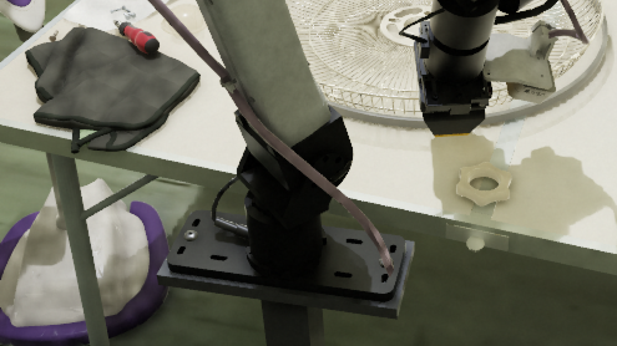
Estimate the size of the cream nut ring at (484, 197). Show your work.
Actual span ≈ 4.7 cm
Opposite edges: (459, 181), (508, 186)
Span in pixels = √((508 - 459)² + (186 - 181)²) = 49 px
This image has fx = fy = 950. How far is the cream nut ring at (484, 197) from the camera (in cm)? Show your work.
Depth = focal length · actual span / span in pixels = 950 · 4.7 / 49 = 91.1 cm
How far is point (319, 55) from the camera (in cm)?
112.5
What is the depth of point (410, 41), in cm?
113.4
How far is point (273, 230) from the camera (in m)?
0.767
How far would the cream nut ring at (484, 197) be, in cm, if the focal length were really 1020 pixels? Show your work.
Depth = focal length · actual span / span in pixels = 1020 · 4.7 / 49 = 97.8 cm
